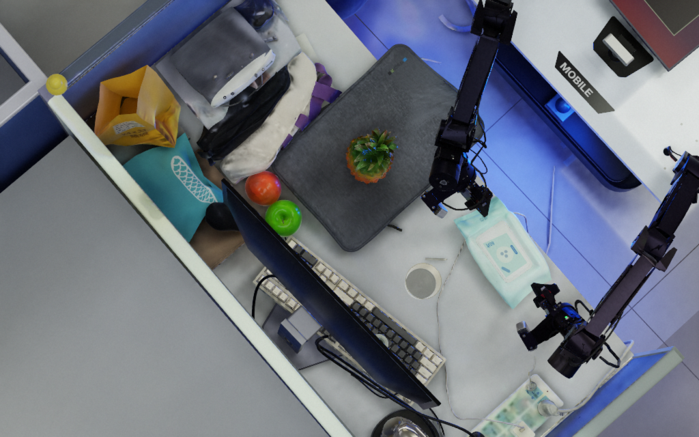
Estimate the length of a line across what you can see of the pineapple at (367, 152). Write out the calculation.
Real size ≈ 10.3 cm
Edges: (349, 146), (393, 163)
Size in the image = √((393 - 349)² + (163 - 146)²) = 47 px
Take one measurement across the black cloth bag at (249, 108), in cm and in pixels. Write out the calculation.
Real size ≈ 27.7 cm
Edges: (200, 156), (288, 72)
Size in the image = √((288 - 200)² + (156 - 72)²) = 122 px
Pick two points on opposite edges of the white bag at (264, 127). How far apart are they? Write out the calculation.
Real size ≈ 32.7 cm
Edges: (222, 171), (324, 68)
Size in the image = √((324 - 222)² + (171 - 68)²) = 145 px
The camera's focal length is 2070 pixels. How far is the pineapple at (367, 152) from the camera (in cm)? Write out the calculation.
Depth = focal length × real size / size in the image = 2070 × 10.3 / 47 = 453.6 cm
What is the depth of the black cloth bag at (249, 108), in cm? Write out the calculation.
Depth = focal length × real size / size in the image = 2070 × 27.7 / 122 = 470.0 cm
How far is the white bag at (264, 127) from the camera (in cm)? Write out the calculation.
Depth = focal length × real size / size in the image = 2070 × 32.7 / 145 = 466.8 cm
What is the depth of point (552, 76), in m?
4.667
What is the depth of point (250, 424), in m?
4.569
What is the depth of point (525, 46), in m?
4.671
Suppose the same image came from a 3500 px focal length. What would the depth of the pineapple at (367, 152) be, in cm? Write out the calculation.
Depth = focal length × real size / size in the image = 3500 × 10.3 / 47 = 767.0 cm
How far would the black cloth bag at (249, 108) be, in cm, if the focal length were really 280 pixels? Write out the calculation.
Depth = focal length × real size / size in the image = 280 × 27.7 / 122 = 63.6 cm
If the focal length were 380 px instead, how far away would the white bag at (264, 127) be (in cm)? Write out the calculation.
Depth = focal length × real size / size in the image = 380 × 32.7 / 145 = 85.7 cm
